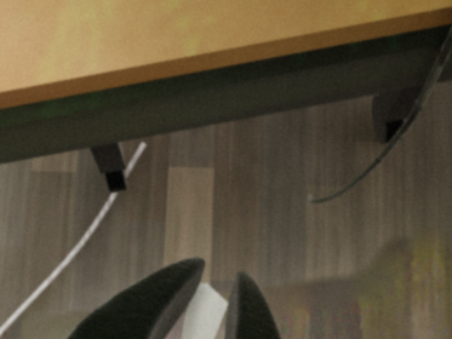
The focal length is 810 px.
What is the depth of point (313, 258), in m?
1.13
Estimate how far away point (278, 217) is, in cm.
114.7
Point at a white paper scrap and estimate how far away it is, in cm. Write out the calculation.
Position in the image: (206, 297)
Edge pixels: (185, 313), (219, 327)
Apparent span = sqrt((219 - 185)^2 + (327 - 313)^2) = 37 px
Real span: about 1.2 cm
Depth = focal length * real span / apparent span = 810 * 1.2 / 37 = 26.3 cm
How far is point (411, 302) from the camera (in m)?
1.11
